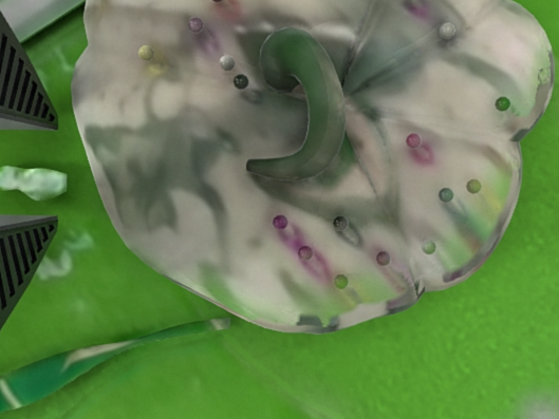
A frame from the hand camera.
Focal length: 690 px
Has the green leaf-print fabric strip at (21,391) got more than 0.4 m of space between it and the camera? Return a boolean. False
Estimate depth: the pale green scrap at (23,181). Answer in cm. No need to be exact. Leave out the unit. 21
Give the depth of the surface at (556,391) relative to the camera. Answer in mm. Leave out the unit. 222
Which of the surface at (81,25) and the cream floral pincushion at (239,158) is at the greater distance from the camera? surface at (81,25)
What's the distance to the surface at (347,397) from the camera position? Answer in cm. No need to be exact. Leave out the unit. 22
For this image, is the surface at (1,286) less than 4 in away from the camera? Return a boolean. False
